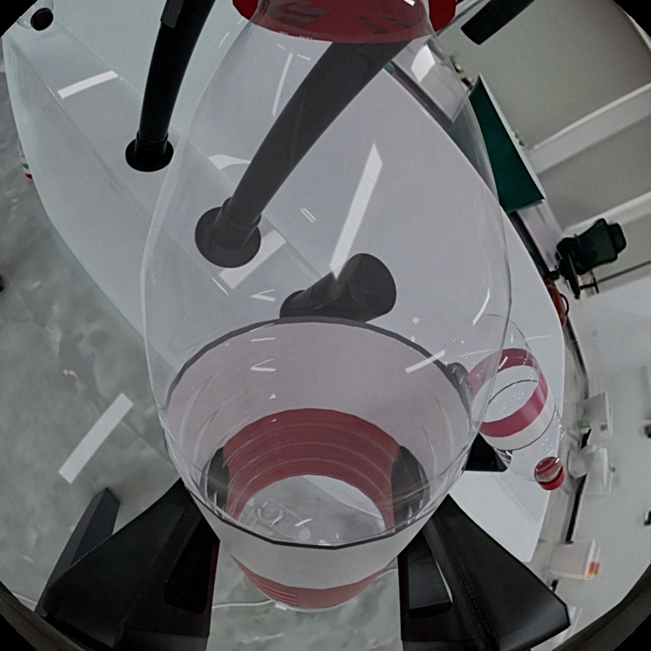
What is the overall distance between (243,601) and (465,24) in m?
1.171

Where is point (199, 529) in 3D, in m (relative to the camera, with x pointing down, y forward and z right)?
(0.066, 0.074, -0.040)

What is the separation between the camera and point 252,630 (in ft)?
1.760

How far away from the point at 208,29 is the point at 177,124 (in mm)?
310

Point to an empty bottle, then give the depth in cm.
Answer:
(279, 407), 2.4 cm

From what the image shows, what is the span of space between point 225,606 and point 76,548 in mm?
587

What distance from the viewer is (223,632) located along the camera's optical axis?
0.495m

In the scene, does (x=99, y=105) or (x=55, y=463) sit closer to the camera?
(x=99, y=105)

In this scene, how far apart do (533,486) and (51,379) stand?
3.821ft

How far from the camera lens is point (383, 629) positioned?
2.417 ft

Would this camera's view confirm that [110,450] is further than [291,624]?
No

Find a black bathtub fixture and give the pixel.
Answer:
[138,152]

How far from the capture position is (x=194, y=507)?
2.39 inches

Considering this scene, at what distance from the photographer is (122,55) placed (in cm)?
37.1

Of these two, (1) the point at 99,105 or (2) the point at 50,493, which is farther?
(2) the point at 50,493

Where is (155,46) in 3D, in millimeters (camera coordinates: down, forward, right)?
(-172, 105, -105)

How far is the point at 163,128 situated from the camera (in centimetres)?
17.2

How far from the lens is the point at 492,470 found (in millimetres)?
223

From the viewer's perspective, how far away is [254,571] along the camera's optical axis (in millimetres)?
52
